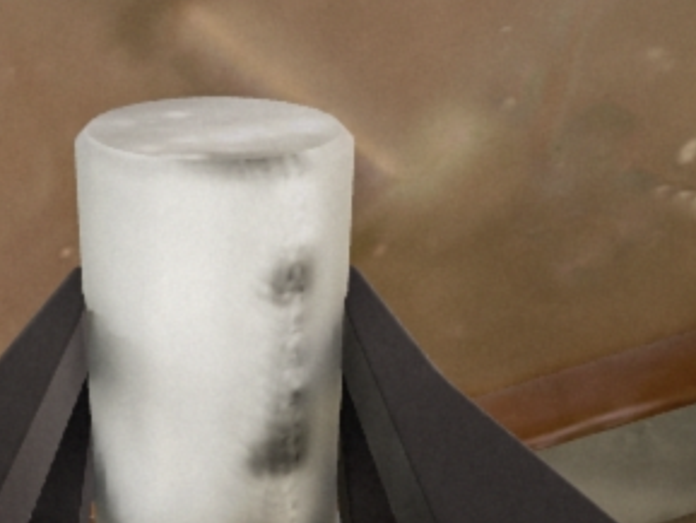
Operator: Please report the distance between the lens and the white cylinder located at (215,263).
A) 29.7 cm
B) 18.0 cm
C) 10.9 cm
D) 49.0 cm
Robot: C)
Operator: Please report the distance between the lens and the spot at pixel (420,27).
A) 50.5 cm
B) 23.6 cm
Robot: B)
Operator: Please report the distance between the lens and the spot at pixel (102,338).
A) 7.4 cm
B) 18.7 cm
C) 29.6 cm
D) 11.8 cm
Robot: D)
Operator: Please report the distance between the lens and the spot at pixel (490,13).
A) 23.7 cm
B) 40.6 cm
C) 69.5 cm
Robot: A)
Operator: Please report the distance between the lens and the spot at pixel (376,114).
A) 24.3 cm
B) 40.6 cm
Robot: A)
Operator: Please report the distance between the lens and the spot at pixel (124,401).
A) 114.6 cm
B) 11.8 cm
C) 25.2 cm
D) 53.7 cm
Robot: B)
